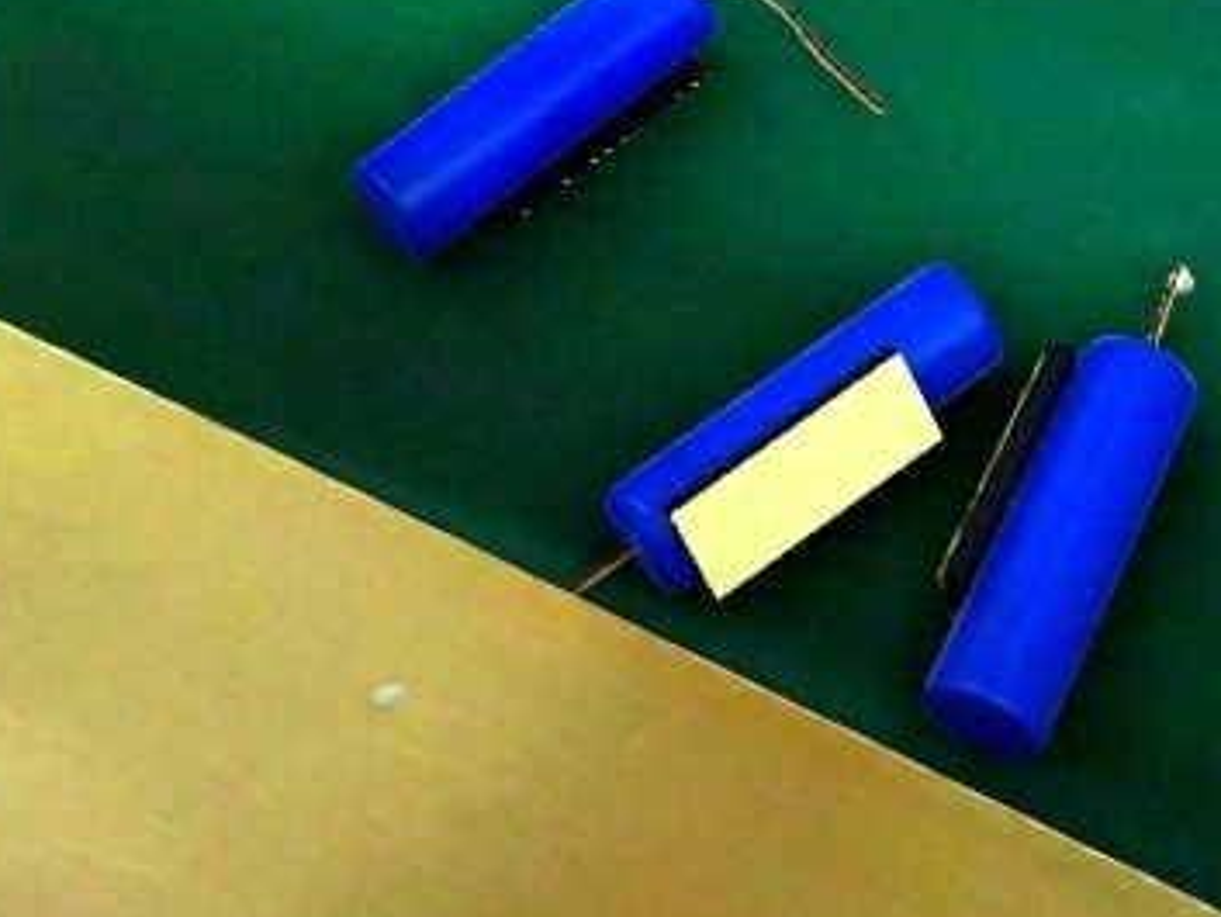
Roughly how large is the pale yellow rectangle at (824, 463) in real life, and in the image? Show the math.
Physical size: about 4.4 cm
Opposite edges: (695, 556), (922, 394)
Size in pixels = sqrt((922 - 695)^2 + (556 - 394)^2) = 279 px
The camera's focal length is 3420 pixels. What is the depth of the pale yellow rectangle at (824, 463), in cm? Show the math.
Distance from the camera = focal length * physical size / size in pixels = 3420 * 4.4 / 279 = 53.9 cm
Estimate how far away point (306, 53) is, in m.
0.616
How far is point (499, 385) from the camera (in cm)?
56.9
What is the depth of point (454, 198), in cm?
57.0
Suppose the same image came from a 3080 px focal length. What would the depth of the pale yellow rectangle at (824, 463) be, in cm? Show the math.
Distance from the camera = focal length * physical size / size in pixels = 3080 * 4.4 / 279 = 48.6 cm
